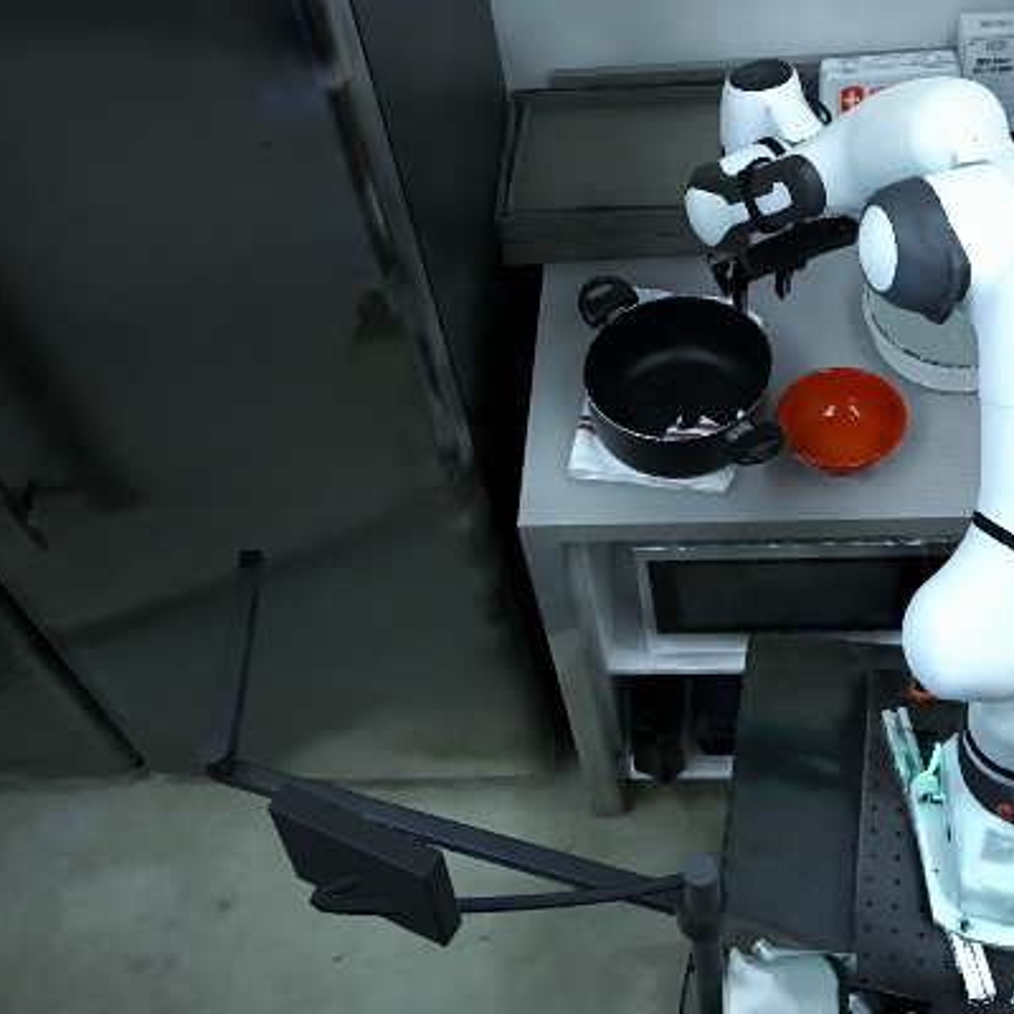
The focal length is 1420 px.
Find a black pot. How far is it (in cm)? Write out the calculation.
Pixel: (695, 361)
Opposite edges: (583, 381), (773, 369)
Apparent size = sqrt((773 - 583)^2 + (381 - 369)^2) = 190 px
True size: about 24.9 cm
Distance from the camera = focal length * true size / apparent size = 1420 * 24.9 / 190 = 186.1 cm
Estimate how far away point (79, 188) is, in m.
1.451
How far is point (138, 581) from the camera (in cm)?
206.0
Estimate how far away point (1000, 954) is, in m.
1.357
